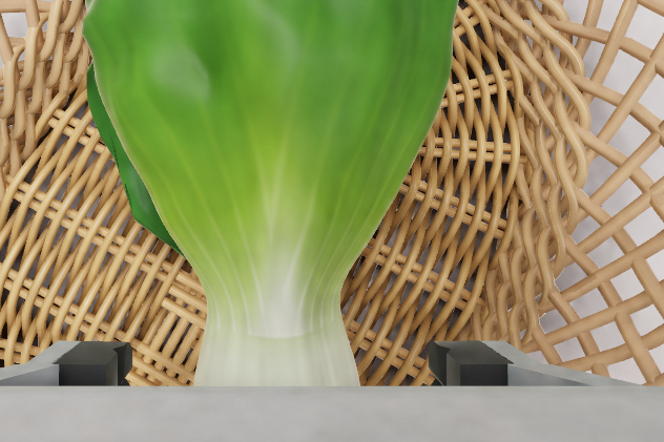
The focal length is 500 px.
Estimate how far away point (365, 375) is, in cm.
17.3
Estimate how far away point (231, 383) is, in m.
0.127
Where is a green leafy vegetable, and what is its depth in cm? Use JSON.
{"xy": [224, 4], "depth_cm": 11.2}
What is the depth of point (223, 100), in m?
0.117
